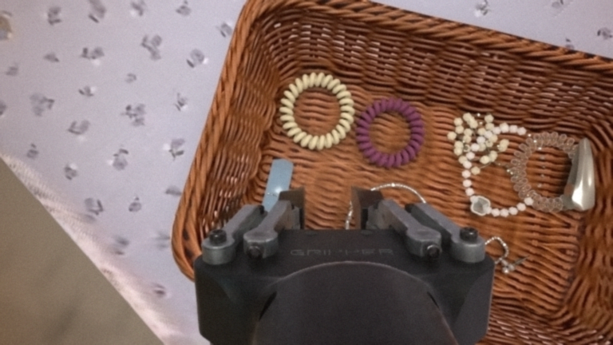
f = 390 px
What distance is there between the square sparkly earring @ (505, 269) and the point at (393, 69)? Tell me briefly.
Around 15.7 centimetres, point to point.

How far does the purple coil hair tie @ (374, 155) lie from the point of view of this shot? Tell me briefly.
About 27.4 centimetres.

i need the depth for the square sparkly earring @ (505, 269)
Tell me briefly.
26.7 centimetres from the camera.

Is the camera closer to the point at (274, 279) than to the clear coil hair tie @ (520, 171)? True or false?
True.

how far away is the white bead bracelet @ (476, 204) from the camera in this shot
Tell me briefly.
Approximately 26.7 centimetres.

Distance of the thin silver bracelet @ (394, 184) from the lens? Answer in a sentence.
That's 27.9 centimetres.

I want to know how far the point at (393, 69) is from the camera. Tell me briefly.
Roughly 27.5 centimetres.

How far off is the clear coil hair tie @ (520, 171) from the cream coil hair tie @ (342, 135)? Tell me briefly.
Best guess: 12.5 centimetres.

